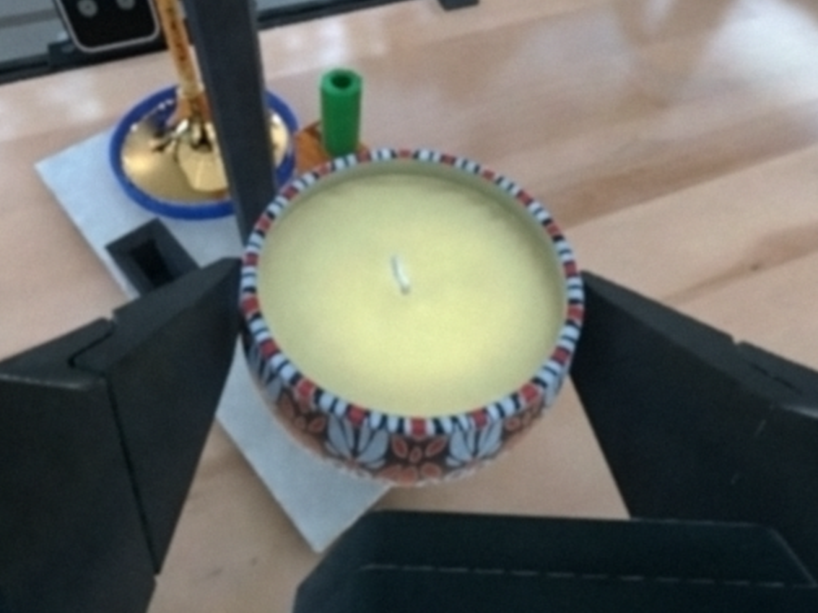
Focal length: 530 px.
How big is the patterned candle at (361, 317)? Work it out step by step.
True span ≈ 5.5 cm
Edge pixels: (239, 317), (582, 317)
Span in the image = 582 − 239 = 343 px
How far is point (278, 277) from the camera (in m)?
0.098
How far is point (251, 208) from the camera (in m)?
0.169
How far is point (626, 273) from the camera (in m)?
0.210
